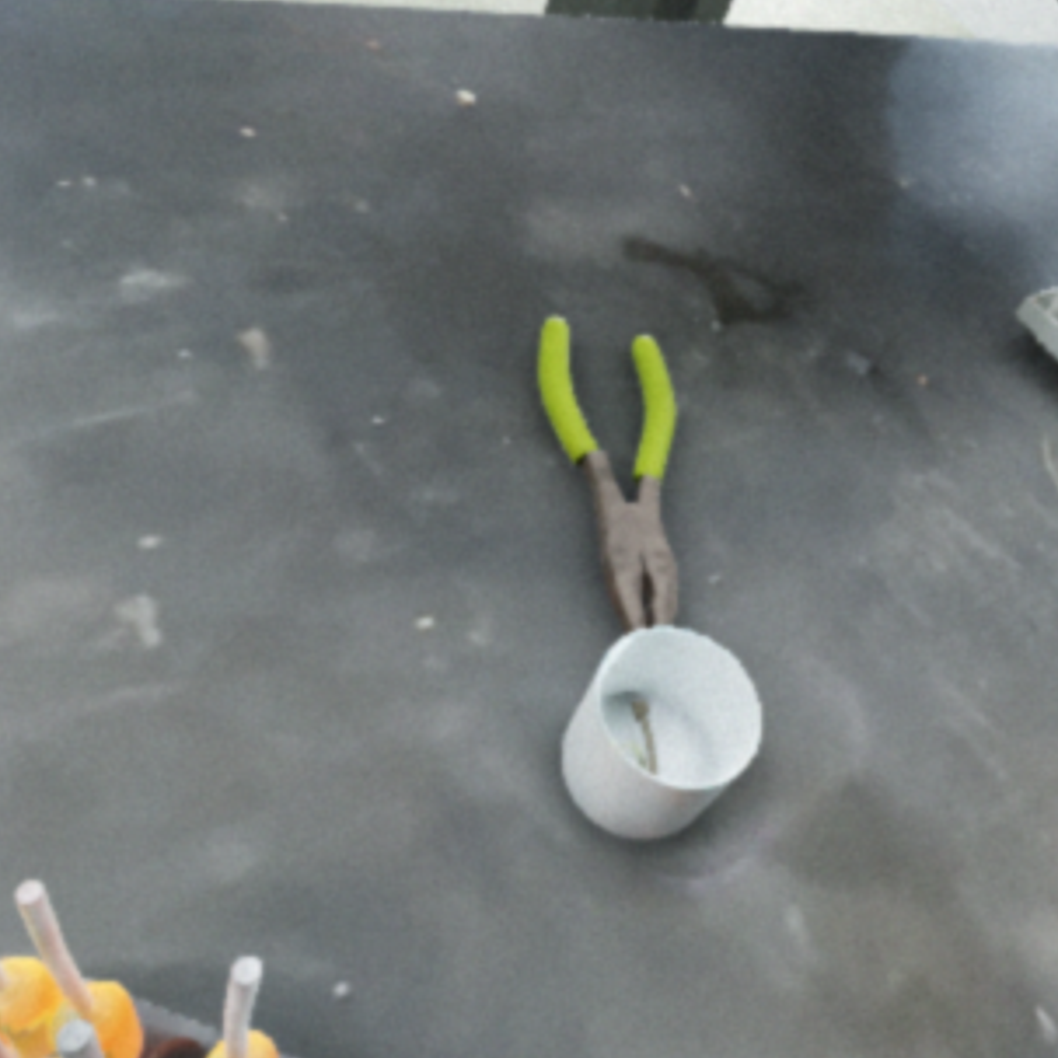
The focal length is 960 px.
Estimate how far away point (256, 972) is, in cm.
12.0
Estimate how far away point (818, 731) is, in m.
0.340
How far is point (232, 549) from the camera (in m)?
0.306
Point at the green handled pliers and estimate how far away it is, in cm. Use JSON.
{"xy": [640, 539], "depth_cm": 35.2}
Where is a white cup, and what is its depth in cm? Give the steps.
Position in the image: (602, 783)
Endpoints: (579, 806), (729, 656)
Apparent size = sqrt((729 - 579)^2 + (806 - 656)^2) = 212 px
Physical size: about 6.4 cm
Distance = focal length * physical size / apparent size = 960 * 6.4 / 212 = 29.0 cm
